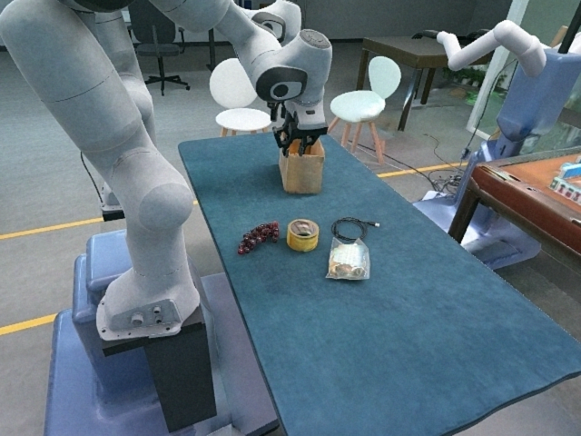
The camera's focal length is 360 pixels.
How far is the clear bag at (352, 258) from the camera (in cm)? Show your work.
Actual size: about 10.9 cm
Edge pixels: (329, 257), (369, 259)
Apparent size = sqrt((369 - 329)^2 + (259 - 257)^2) = 40 px
Depth = focal length * actual size / apparent size = 360 * 10.9 / 40 = 98.1 cm
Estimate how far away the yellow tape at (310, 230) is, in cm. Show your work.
Actual size: about 8.9 cm
Edge pixels: (288, 235), (318, 235)
Apparent size = 318 - 288 = 30 px
Depth = focal length * actual size / apparent size = 360 * 8.9 / 30 = 106.8 cm
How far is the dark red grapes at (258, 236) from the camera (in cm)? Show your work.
Actual size: about 13.2 cm
Edge pixels: (238, 245), (278, 229)
Apparent size = sqrt((278 - 238)^2 + (245 - 229)^2) = 43 px
Depth = focal length * actual size / apparent size = 360 * 13.2 / 43 = 110.5 cm
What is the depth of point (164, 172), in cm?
59.0
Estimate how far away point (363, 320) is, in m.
0.872
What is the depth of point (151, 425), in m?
1.065
